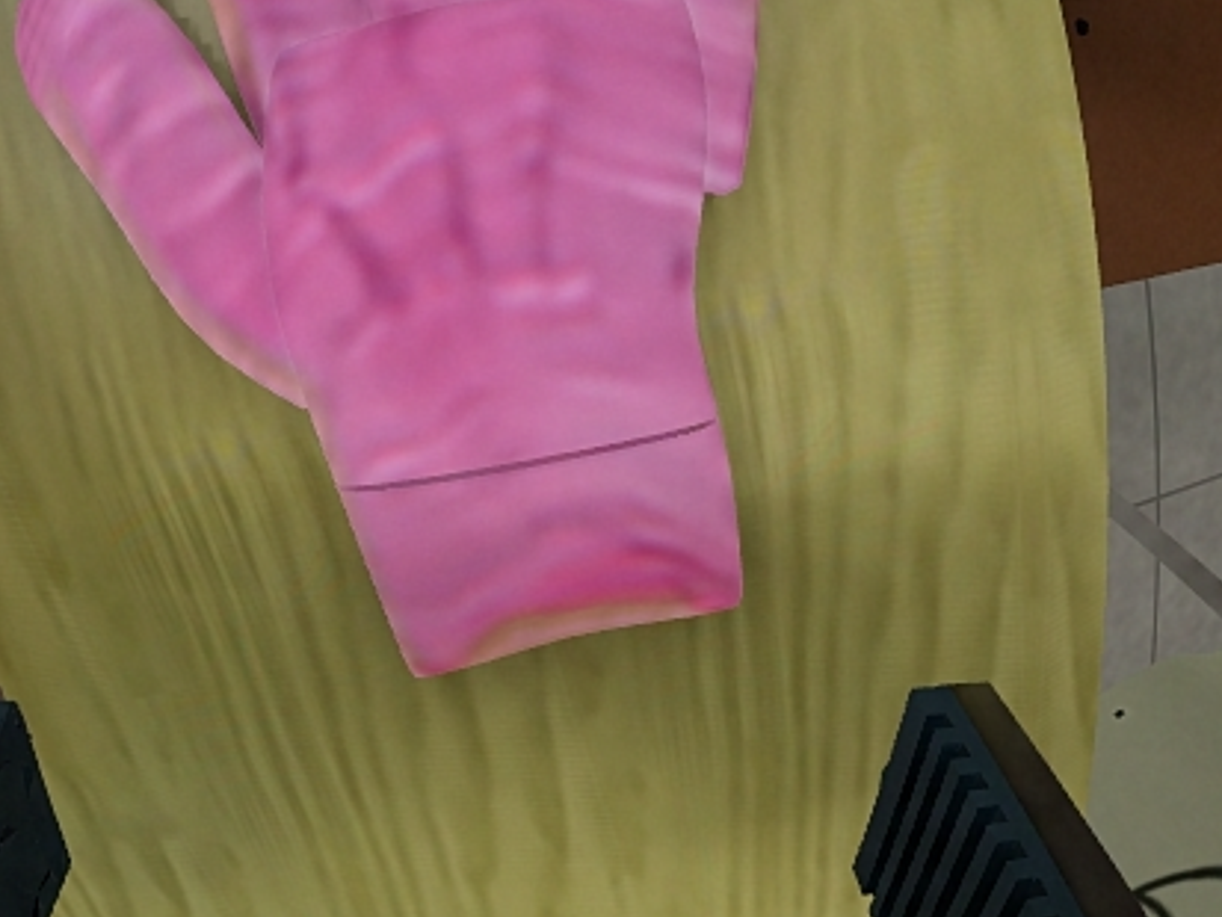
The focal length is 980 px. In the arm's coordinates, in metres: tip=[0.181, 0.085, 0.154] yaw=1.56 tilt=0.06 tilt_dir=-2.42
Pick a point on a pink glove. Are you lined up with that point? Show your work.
Pink glove: at (477, 391)
Spot straight below the gripper: (489, 508)
Error right in the picture ≈ -0.002 m
Error up in the picture ≈ 0.019 m
Picture right, in the arm's axes = (cos(yaw), sin(yaw)) = (cos(1.56), sin(1.56)) = (0.011, 1.000)
Picture up, in the arm's axes = (-sin(yaw), cos(yaw)) = (-1.000, 0.011)
Move = error right × picture right + error up × picture up = -0.002 × (0.011, 1.000) + 0.019 × (-1.000, 0.011) = (-0.019, -0.002) m
Goal = tip + move = (0.181, 0.085) + (-0.019, -0.002) = (0.162, 0.083) m
Distance to move = √((-0.019)² + (-0.002)²) = 0.019 m
Lined up (within 0.02 m)? 0.019 < 0.02, so yes
